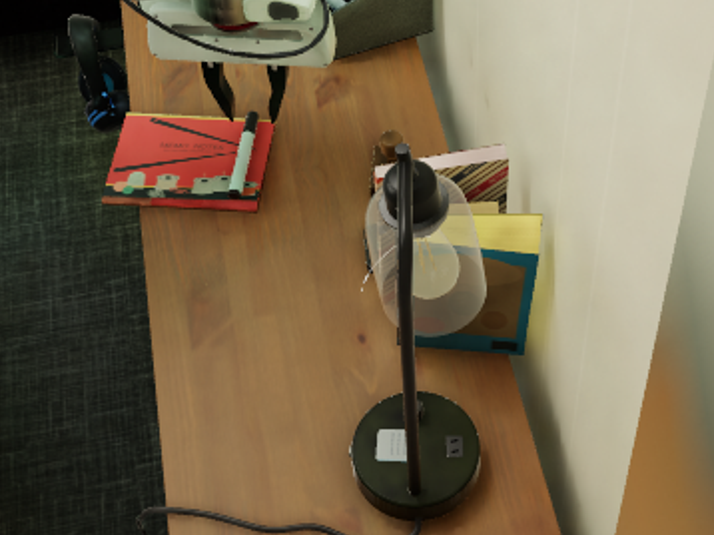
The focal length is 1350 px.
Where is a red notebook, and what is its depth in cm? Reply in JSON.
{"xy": [150, 174], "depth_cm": 154.8}
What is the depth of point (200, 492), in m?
1.301
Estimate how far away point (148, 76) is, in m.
1.665
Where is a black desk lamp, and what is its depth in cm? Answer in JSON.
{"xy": [423, 256], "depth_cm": 108.5}
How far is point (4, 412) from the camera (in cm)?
220.7
